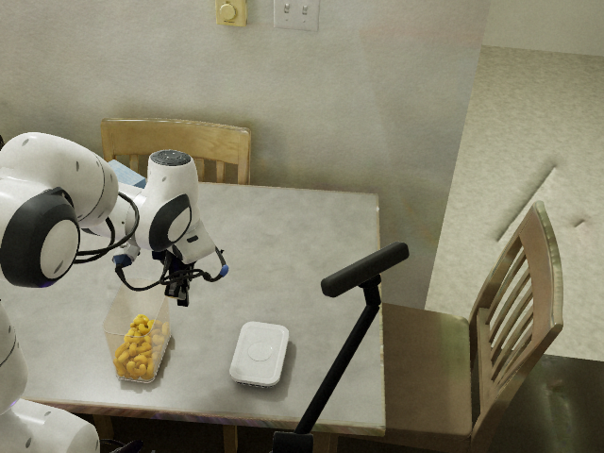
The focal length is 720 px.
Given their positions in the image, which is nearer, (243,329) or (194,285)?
(243,329)

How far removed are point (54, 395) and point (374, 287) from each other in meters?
0.741

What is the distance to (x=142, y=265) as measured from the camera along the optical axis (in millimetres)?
1756

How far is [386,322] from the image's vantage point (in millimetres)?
2049

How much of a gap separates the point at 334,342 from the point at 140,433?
96.8 centimetres

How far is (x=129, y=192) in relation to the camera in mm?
1181

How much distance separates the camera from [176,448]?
2225 millimetres

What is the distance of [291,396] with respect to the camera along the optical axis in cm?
148.3

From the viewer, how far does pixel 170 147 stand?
201.9 centimetres

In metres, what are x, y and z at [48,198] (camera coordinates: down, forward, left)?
(-0.031, 0.799, 0.282)

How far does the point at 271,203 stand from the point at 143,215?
81.8 cm

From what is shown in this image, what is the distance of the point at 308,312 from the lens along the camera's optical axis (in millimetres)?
1659

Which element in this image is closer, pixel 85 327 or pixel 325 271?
pixel 85 327

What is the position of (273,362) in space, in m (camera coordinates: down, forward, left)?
(0.287, 1.508, 0.061)

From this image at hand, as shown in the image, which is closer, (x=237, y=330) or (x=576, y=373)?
(x=237, y=330)

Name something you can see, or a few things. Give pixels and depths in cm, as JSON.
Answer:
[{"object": "clear container", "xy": [143, 353], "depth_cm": 142.8}, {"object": "chair", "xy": [442, 411], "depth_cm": 182.8}, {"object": "white lid", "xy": [262, 369], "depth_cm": 149.4}]

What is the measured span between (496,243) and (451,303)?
0.421m

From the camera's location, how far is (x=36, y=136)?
0.866m
